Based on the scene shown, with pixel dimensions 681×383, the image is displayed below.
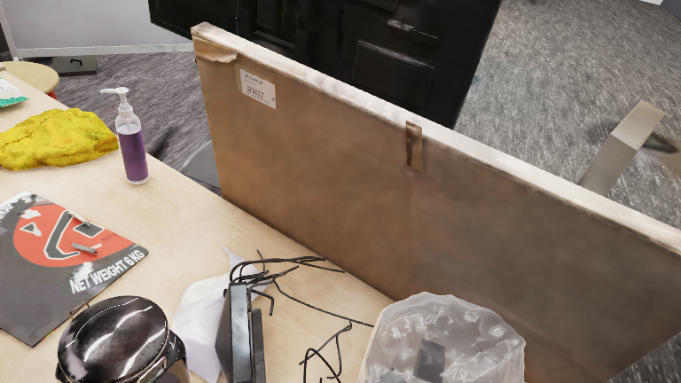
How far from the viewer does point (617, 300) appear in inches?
19.69

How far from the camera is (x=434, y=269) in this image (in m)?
0.662

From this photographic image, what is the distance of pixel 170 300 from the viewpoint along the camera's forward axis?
713 mm

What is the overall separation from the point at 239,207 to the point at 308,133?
34.4cm

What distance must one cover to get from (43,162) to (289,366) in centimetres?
68.7

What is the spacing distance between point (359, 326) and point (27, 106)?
38.94 inches

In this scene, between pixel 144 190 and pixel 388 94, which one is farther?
pixel 388 94

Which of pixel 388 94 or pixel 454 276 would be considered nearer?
pixel 454 276

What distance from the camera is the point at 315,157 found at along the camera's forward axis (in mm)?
666

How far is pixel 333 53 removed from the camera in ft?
5.105

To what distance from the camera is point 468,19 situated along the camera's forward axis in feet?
4.186

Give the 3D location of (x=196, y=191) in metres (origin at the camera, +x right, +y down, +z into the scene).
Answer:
(-0.313, -0.001, 0.926)

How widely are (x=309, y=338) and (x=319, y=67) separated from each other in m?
1.162

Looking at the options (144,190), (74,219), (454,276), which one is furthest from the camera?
(144,190)

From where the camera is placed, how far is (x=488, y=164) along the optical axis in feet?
1.614

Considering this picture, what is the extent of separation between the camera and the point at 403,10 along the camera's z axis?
1.351 m

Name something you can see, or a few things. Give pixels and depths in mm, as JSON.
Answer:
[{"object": "brown cardboard box", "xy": [499, 217], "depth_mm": 528}, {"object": "purple pump bottle", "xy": [134, 170], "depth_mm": 886}, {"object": "yellow cloth", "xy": [89, 137], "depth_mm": 938}]

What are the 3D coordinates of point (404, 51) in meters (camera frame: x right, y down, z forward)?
(0.214, -0.464, 1.414)
